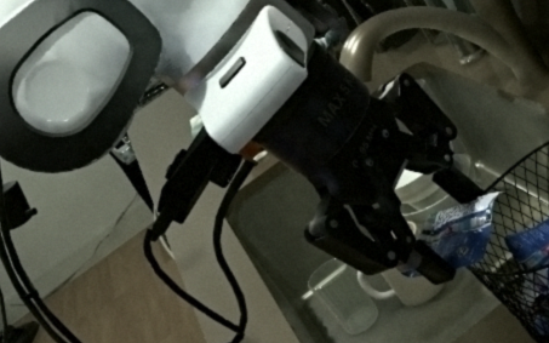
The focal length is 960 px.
Operator: Depth ordering question: the blue sachet seen at x=467, y=241 in front of the glass seen at x=336, y=298 relative to the camera? Reply YES or NO.
Robot: YES
Operator: Depth ordering question: pixel x=272, y=93 in front of pixel x=461, y=101 relative to the camera? Reply YES or NO.
Robot: YES
Operator: Depth ordering question: pixel x=524, y=235 in front of pixel x=522, y=55 relative to the camera? Reply YES or NO.
Robot: YES
Operator: Depth ordering question: pixel x=545, y=273 in front of pixel x=348, y=170 relative to the camera? Reply YES or NO.
Robot: NO
Operator: Pixel x=272, y=93 from the glass seen at x=336, y=298, distance (cm)? Number only.
Robot: 88.4
